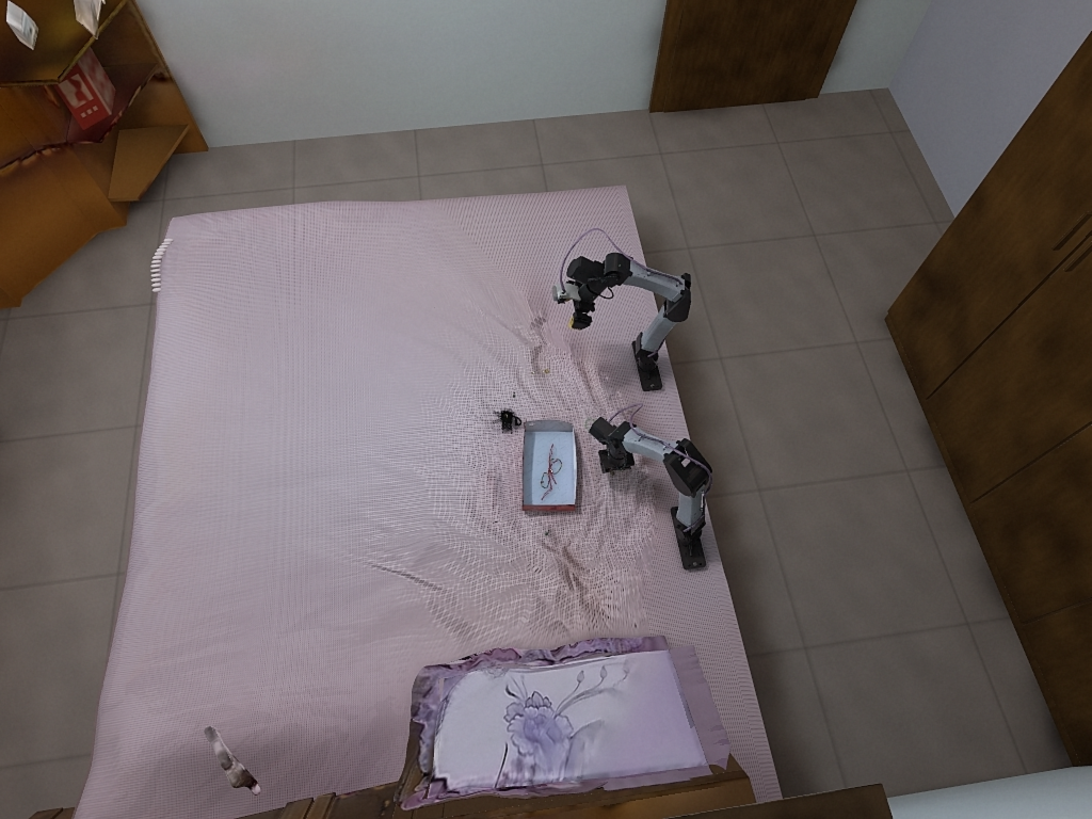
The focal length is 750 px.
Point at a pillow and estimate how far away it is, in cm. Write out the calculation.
Position in the image: (660, 717)
Edge pixels: (409, 733), (714, 703)
Size in the image = sqrt((714 - 409)^2 + (733 - 703)^2) = 306 px
Physical size ≈ 79.0 cm
Depth = focal length * physical size / size in the image = 750 * 79.0 / 306 = 193.6 cm
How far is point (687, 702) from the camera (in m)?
1.948
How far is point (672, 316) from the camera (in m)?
2.233
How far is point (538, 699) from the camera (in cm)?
194.2
